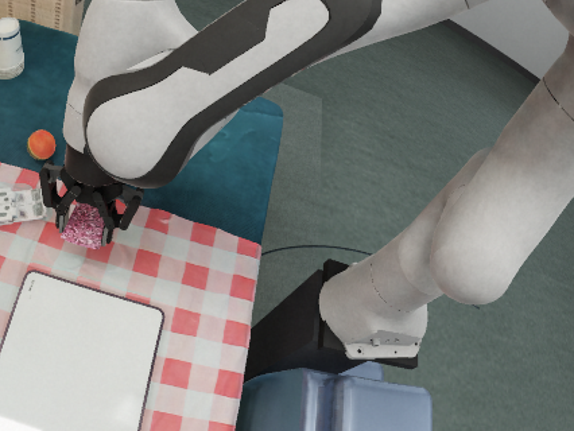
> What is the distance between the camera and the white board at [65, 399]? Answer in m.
0.526 m.
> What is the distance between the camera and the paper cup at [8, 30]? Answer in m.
0.683 m.
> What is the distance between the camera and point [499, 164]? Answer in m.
0.440 m.
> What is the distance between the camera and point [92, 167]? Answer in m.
0.461 m.
